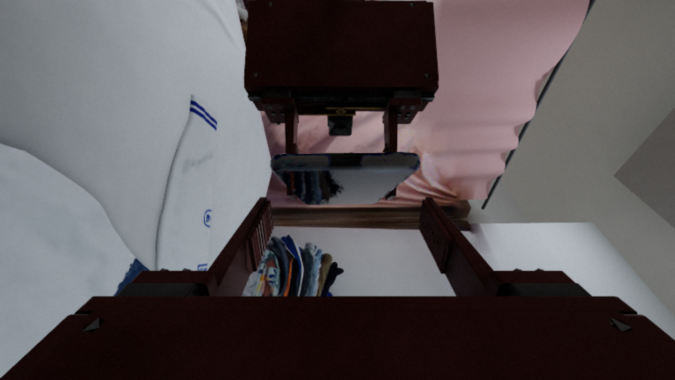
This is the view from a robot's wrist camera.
Input: Compare the depth of the folded patterned garment located at 271,286 and the folded black trousers located at 328,282. Which is farther?
Output: the folded black trousers
Input: Which has more distance from the camera: the folded dark jeans located at 273,244 or point 417,38?
Output: the folded dark jeans located at 273,244
Input: Based on this photo, what's the distance between the folded black trousers located at 328,282 and the folded blue garment located at 294,252 in centimeters?
Output: 22.5 cm
Input: Along the camera's viewing axis, how much farther is the folded khaki trousers located at 328,259 than point 33,276 in centimeters?
Output: 108.7 cm
Input: Between point 38,230 and the folded blue garment located at 294,252, which is nearer the lens?
Output: point 38,230
